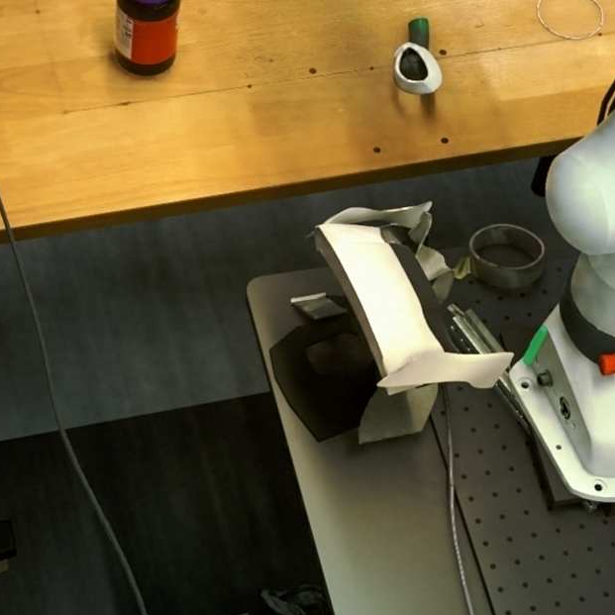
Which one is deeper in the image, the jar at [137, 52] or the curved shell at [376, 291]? jar
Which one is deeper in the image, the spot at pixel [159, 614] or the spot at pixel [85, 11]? spot at pixel [159, 614]
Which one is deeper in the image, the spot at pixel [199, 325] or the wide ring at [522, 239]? spot at pixel [199, 325]
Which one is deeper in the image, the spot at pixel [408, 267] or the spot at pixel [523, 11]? spot at pixel [523, 11]
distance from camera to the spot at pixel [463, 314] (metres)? 2.04
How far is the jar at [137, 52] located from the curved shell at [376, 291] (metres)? 0.51
